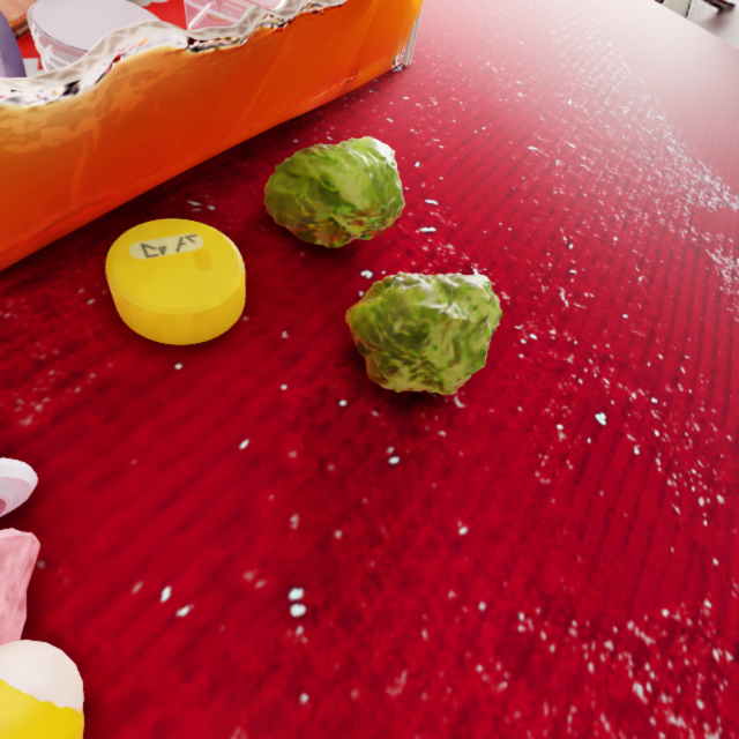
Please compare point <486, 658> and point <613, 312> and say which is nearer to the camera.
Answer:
point <486, 658>
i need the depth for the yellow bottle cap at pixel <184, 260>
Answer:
4.1 inches
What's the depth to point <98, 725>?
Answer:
2.7 inches
